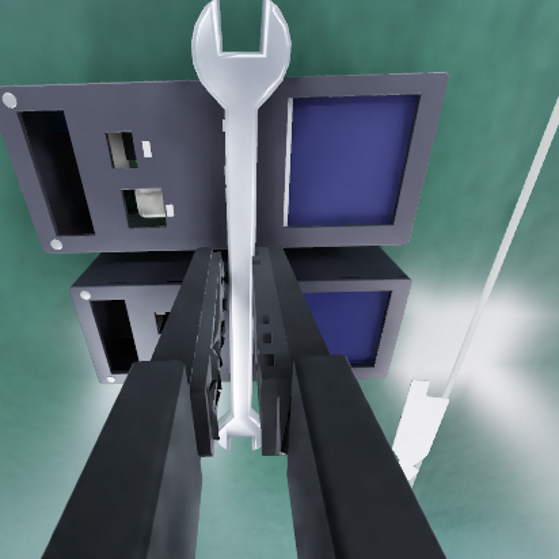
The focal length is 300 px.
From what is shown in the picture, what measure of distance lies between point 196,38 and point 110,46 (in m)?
0.065

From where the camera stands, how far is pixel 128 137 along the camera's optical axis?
0.064 metres

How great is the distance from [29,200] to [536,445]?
29.8cm

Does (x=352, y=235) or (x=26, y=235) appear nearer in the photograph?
(x=352, y=235)

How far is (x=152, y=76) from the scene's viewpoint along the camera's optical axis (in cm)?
8.6

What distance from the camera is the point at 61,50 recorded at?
0.078 metres

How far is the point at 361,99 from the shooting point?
6.4cm

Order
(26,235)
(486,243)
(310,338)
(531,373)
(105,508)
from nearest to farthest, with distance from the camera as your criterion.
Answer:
1. (105,508)
2. (310,338)
3. (26,235)
4. (486,243)
5. (531,373)

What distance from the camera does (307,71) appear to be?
0.093 metres

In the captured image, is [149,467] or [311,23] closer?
[149,467]

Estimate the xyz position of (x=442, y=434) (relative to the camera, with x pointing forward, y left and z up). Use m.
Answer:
(0.214, -0.095, -0.091)

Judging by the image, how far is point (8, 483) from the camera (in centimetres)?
20.2

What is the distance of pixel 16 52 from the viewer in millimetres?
76

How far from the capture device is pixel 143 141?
5.9cm

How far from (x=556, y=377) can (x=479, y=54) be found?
17.6 centimetres

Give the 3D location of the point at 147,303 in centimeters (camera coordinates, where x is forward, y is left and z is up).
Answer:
(8.3, 3.9, -0.6)

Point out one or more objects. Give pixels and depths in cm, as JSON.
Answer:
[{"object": "silver wrench", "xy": [229, 86], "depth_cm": 4.7}]

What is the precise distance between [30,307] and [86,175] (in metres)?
0.105
